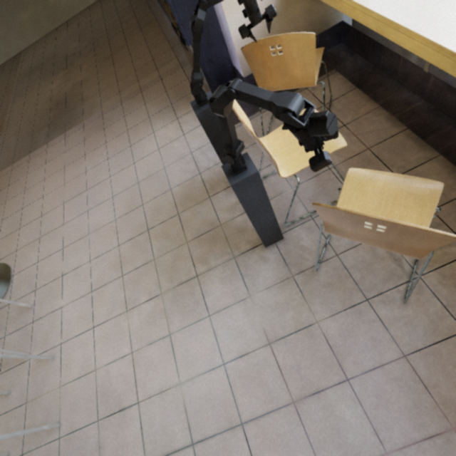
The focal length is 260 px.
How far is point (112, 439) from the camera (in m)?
1.57
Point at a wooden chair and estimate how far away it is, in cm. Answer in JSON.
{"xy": [367, 206], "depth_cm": 122.8}
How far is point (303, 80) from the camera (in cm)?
167.7
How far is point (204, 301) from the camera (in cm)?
176.6
